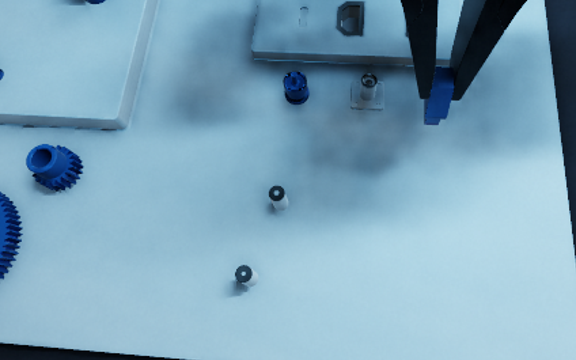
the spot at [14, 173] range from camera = 26.1 cm
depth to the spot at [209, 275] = 23.3 cm
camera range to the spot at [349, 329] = 21.9 cm
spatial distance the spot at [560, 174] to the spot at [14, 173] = 28.6 cm
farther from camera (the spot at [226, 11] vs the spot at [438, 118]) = the spot at [226, 11]
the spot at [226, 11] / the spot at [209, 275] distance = 15.6 cm
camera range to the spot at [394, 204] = 23.5 cm
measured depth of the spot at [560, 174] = 23.1 cm
